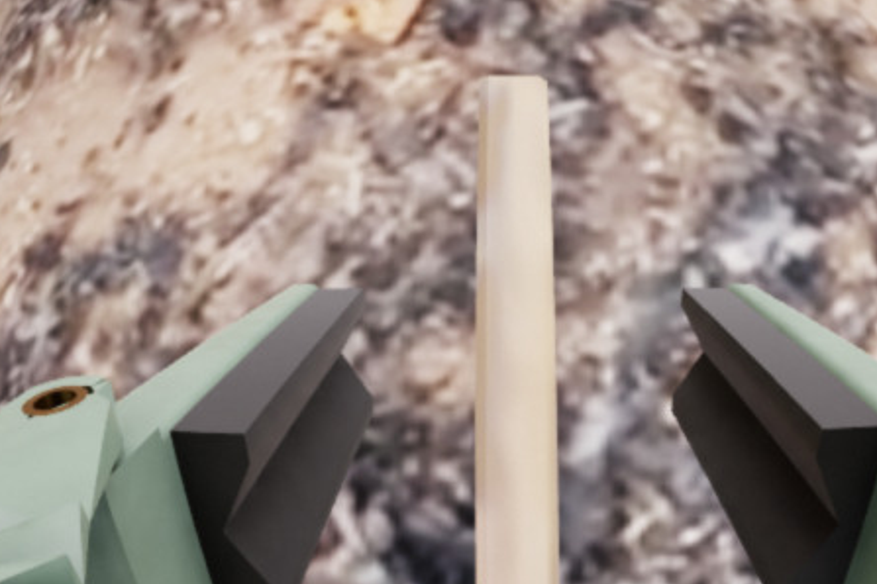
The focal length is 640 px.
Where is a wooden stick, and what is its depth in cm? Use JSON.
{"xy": [509, 130], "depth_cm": 12.7}
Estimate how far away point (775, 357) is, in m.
0.07
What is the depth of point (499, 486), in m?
0.11
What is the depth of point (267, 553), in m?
0.06
